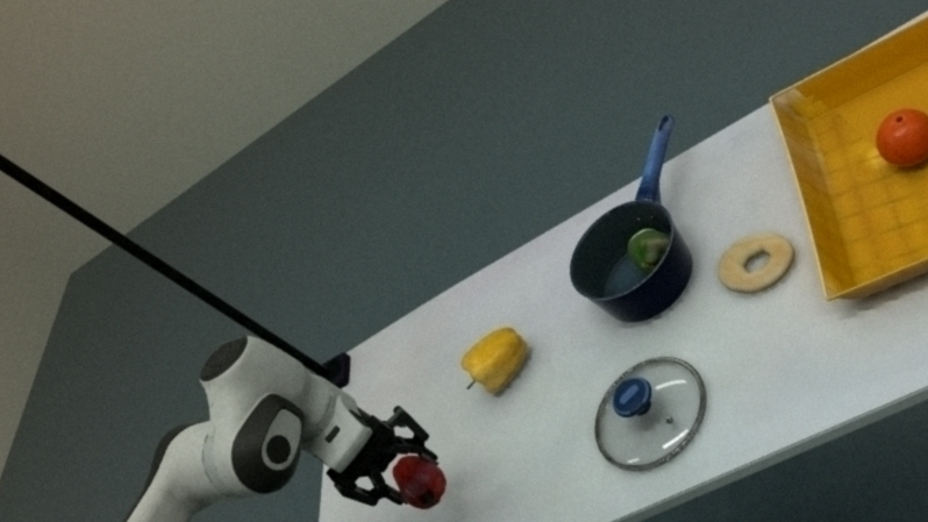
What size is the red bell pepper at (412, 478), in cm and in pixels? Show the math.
Real size ≈ 8.1 cm
Endpoints: (393, 468), (442, 495)
Apparent size = √((442 − 393)² + (495 − 468)²) = 56 px
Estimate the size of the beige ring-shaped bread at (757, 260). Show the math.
Real size ≈ 10.3 cm
Endpoints: (727, 288), (784, 237)
Apparent size = √((784 − 727)² + (288 − 237)²) = 76 px
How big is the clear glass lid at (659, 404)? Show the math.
Real size ≈ 17.1 cm
Endpoints: (605, 459), (695, 369)
Apparent size = √((695 − 605)² + (459 − 369)²) = 127 px
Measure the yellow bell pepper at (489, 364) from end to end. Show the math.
Real size ≈ 11.6 cm
Endpoints: (466, 388), (519, 334)
Apparent size = √((519 − 466)² + (388 − 334)²) = 76 px
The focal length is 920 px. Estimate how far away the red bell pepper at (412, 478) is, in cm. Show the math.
Distance = focal length × real size ÷ apparent size = 920 × 8.1 ÷ 56 = 133.1 cm
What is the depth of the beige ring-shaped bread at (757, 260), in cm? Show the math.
Distance = focal length × real size ÷ apparent size = 920 × 10.3 ÷ 76 = 124.7 cm
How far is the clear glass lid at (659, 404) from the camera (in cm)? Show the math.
Distance = focal length × real size ÷ apparent size = 920 × 17.1 ÷ 127 = 123.9 cm
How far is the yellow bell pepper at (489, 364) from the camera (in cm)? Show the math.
Distance = focal length × real size ÷ apparent size = 920 × 11.6 ÷ 76 = 140.4 cm
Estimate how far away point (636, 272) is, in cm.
139.0
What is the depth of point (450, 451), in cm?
143.3
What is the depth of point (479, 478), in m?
1.368
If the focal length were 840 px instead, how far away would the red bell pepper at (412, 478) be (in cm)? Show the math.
Distance = focal length × real size ÷ apparent size = 840 × 8.1 ÷ 56 = 121.5 cm
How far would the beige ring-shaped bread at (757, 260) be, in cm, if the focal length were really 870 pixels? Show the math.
Distance = focal length × real size ÷ apparent size = 870 × 10.3 ÷ 76 = 117.9 cm
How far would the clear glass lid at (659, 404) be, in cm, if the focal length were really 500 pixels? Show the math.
Distance = focal length × real size ÷ apparent size = 500 × 17.1 ÷ 127 = 67.3 cm
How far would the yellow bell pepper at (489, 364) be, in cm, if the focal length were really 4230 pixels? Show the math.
Distance = focal length × real size ÷ apparent size = 4230 × 11.6 ÷ 76 = 645.6 cm
